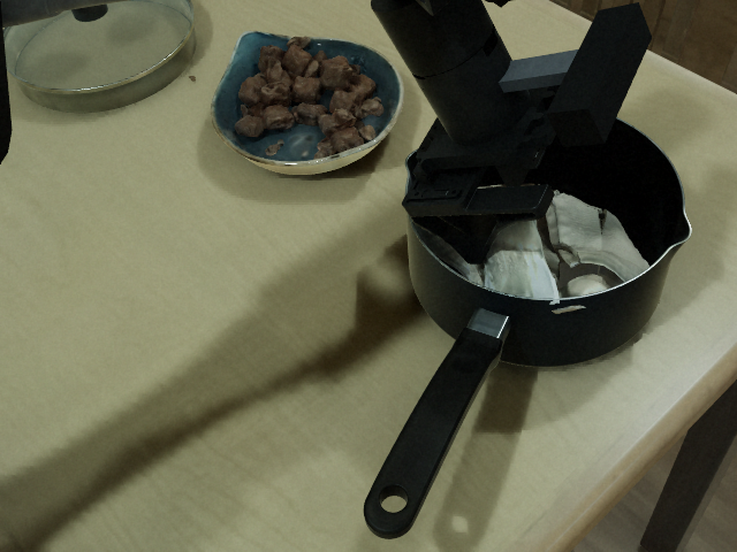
Estimate the distance from the camera to point column 654, row 301.
A: 339.7 cm
B: 111.9 cm
C: 195.0 cm
D: 64.2 cm
Answer: D
ok so the black pot seen at column 468, row 311 and the blue bowl seen at column 226, row 120, which one is further away from the camera in this shot
A: the black pot
B: the blue bowl
Answer: B
Is point column 349, row 29 less than 200 cm out from the lens?
A: Yes
B: No
Answer: A
In this picture, how far from the camera is point column 120, row 101?
A: 185.2 cm
B: 19.6 cm
C: 87.6 cm
D: 41.4 cm
Answer: C
What's the z-distance of point column 174, row 132 from the camera?
A: 180.7 cm
B: 85.2 cm
Answer: B
Guess how far point column 255, row 27 is from the lens.
A: 95.2 cm
B: 61.1 cm
Answer: A
At what distance from the camera does point column 365, row 71 appear?
A: 169.4 cm
B: 86.3 cm
Answer: B
